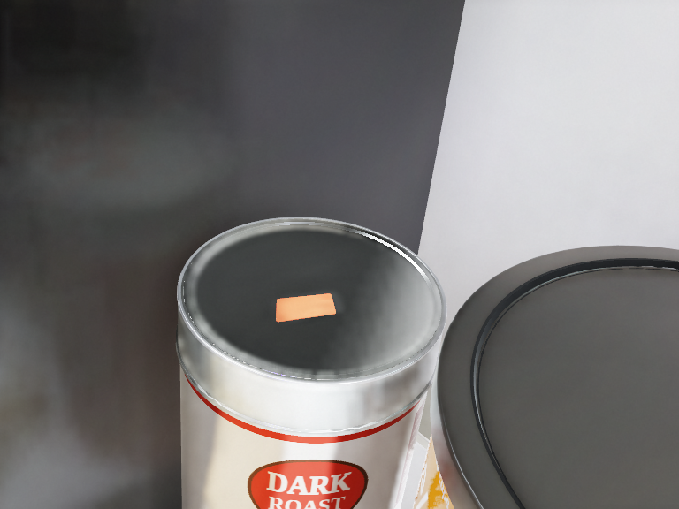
How far away from the viewer does pixel (x=448, y=15) sit? [centimeters]
35 centimetres or so.
depth check: pixel (x=118, y=75) vs pixel (x=397, y=141), which is farther
I think pixel (x=397, y=141).
For pixel (x=431, y=41) and pixel (x=26, y=170), how much farther from the camera is the first? [centimeters]
Just about 11 centimetres.
What depth would a depth sensor at the camera report for pixel (x=287, y=44)? [centimeters]
29 centimetres from the camera.
Guess how far pixel (x=551, y=82) is from the lens. [centimeters]
It's about 35 centimetres away.
